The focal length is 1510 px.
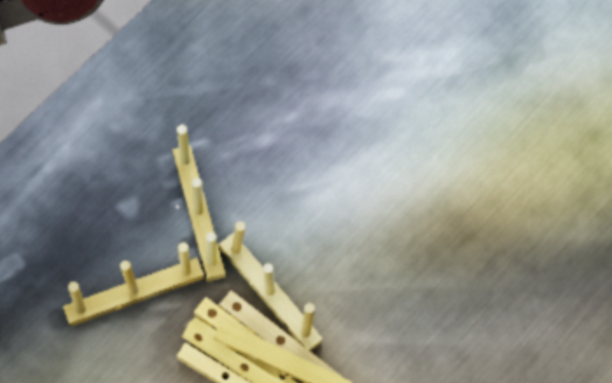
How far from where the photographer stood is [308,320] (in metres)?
1.380

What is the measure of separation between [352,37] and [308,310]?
0.331 meters

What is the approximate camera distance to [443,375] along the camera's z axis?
1.445 metres

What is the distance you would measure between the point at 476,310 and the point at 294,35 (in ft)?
1.105

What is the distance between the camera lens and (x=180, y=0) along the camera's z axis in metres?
1.554

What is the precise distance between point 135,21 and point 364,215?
0.308 meters

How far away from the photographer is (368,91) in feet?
5.028

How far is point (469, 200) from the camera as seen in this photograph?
4.926 ft

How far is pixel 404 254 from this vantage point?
1481mm

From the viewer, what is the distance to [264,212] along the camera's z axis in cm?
148.8

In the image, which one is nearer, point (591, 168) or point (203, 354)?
point (203, 354)

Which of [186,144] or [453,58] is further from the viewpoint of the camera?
[453,58]

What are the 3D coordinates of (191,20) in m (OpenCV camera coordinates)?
(-0.117, -0.175, 1.548)

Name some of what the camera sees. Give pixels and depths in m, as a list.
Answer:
- peg rack [201, 224]: 1.466 m

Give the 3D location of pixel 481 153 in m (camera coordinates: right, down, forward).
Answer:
(0.177, -0.039, 1.518)

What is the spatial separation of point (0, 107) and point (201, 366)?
99.3 centimetres

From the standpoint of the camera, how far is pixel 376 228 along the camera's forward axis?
1.488 metres

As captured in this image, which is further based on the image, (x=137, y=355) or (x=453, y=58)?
(x=453, y=58)
